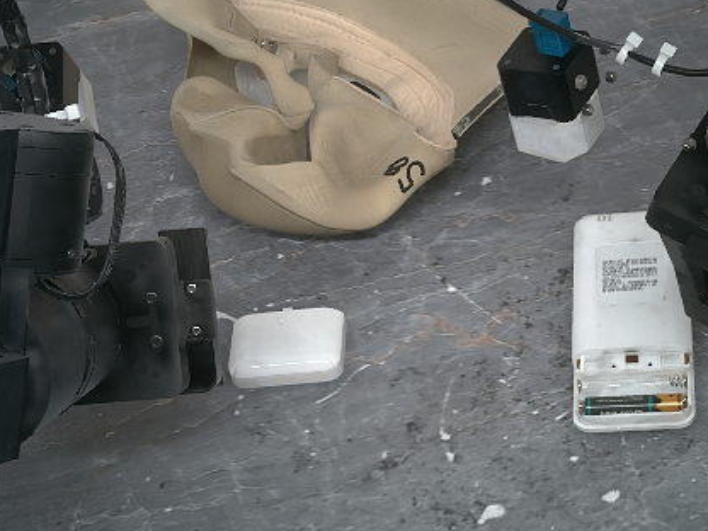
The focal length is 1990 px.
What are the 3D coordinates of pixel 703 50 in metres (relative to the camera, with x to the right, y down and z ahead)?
(0.188, -0.116, 1.063)

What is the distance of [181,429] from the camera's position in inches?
36.52

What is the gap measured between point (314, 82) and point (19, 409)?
39.8 cm

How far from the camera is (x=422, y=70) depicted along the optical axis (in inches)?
41.57

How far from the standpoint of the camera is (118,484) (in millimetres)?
910

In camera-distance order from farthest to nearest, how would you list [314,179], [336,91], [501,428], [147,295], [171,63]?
1. [171,63]
2. [336,91]
3. [314,179]
4. [501,428]
5. [147,295]

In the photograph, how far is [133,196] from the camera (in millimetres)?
1057

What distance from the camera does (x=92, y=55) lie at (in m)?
1.155

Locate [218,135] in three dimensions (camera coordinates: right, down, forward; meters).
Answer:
(-0.067, -0.064, 0.981)

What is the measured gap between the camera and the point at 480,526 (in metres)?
0.854

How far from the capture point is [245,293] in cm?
98.7

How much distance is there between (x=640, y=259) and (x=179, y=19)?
278 mm

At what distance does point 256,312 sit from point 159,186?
119 mm

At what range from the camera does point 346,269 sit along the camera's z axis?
0.987 meters

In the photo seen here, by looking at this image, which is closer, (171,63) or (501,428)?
(501,428)

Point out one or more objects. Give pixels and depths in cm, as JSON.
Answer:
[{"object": "beige cap", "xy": [278, 68], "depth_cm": 102.3}]

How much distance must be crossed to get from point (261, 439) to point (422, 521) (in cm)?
9.4

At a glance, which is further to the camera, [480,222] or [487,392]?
[480,222]
